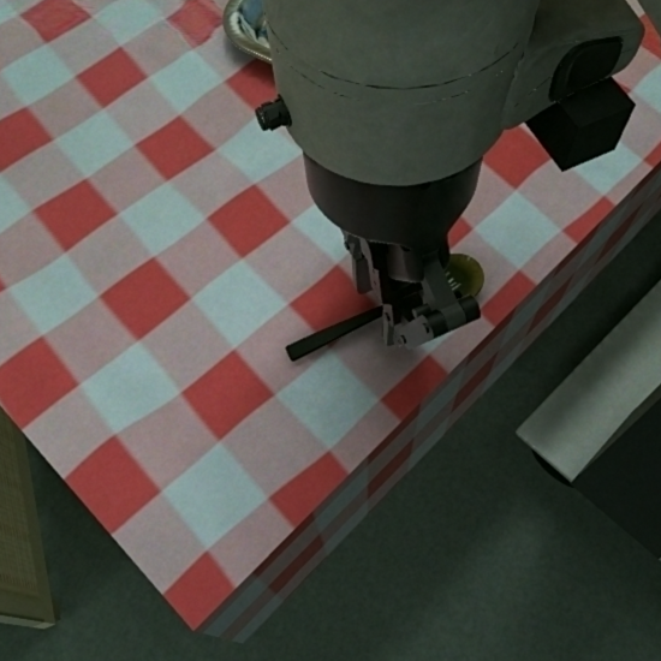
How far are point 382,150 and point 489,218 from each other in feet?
0.799

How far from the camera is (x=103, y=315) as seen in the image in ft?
1.440

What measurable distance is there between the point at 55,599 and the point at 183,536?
83.3 centimetres

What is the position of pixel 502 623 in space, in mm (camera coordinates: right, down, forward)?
(257, 436, 1026)

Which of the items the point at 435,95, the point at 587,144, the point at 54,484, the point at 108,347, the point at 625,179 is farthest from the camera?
the point at 54,484

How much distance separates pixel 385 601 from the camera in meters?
1.048

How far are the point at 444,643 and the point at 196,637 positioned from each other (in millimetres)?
368

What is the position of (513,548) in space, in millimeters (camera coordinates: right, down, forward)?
(285, 339, 1073)

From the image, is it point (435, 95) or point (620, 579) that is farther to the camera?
point (620, 579)

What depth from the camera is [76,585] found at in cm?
108.2

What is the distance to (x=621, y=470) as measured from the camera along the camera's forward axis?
2.592 ft

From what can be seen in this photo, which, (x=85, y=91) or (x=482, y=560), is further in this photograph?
(x=482, y=560)

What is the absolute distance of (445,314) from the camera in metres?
0.307

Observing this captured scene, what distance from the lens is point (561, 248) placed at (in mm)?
445

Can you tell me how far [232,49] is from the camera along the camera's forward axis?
1.759 feet

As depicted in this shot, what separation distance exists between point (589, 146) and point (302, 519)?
23.4 cm

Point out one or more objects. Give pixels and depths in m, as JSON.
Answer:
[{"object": "dark spoon", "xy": [351, 325], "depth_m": 0.418}]

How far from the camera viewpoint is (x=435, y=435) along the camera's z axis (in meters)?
0.528
